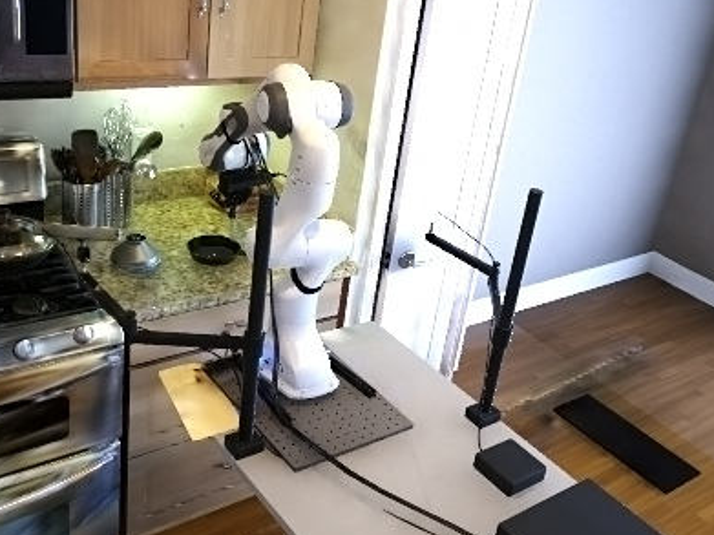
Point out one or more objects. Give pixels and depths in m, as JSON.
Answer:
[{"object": "oven door", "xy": [66, 406], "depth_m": 2.141}, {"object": "flat yellow sheet", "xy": [212, 406], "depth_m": 2.005}, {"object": "small black frying pan", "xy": [216, 249], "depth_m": 2.577}]

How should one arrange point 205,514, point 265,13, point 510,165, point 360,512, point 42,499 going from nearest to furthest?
point 360,512
point 42,499
point 265,13
point 205,514
point 510,165

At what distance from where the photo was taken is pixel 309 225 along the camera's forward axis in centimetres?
197.1

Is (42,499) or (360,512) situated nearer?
(360,512)

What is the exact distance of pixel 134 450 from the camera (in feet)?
7.961

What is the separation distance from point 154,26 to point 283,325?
885 mm

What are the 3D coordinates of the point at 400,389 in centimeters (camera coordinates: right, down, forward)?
(11.2, 31.2, 216.5)

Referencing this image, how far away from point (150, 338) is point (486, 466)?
77.9cm

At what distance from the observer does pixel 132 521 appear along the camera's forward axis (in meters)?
2.546

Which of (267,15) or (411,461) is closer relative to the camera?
(411,461)

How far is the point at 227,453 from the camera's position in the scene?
6.142ft

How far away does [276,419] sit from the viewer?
1.968 meters

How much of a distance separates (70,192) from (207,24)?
615 millimetres

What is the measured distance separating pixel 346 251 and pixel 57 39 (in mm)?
853

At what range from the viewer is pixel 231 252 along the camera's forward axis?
8.427 ft

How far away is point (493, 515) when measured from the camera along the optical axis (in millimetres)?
1794

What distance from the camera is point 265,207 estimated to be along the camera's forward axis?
160.9 centimetres

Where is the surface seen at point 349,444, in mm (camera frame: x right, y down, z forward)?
(-16, 399, 1919)
